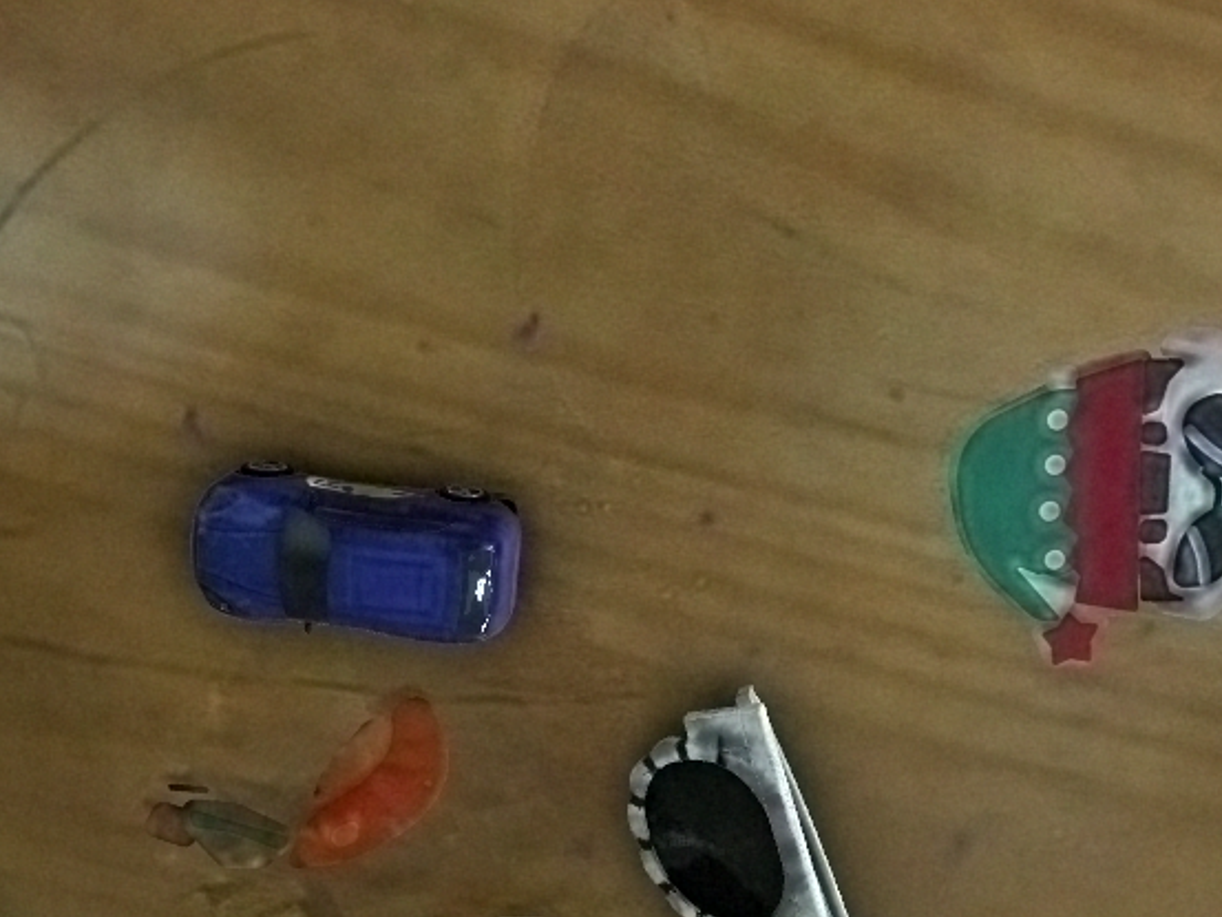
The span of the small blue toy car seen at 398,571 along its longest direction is 6.9 centimeters.
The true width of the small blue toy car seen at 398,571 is 3.0 centimeters.
